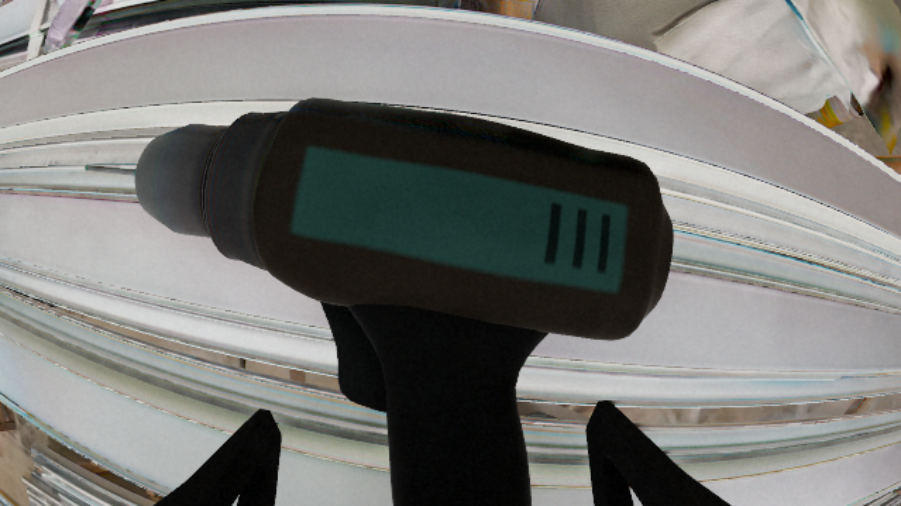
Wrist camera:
<question>distance gripper fingertips→the spot at column 248, row 179, in mm? Tell me briefly.</question>
<answer>Close to 81 millimetres.</answer>
<question>distance gripper fingertips→the spot at column 552, row 378, in mm? Tell me briefly.</question>
<answer>Close to 86 millimetres.</answer>
<question>distance gripper fingertips→the spot at column 451, row 358, in mm? Tell me briefly.</question>
<answer>Close to 19 millimetres.</answer>
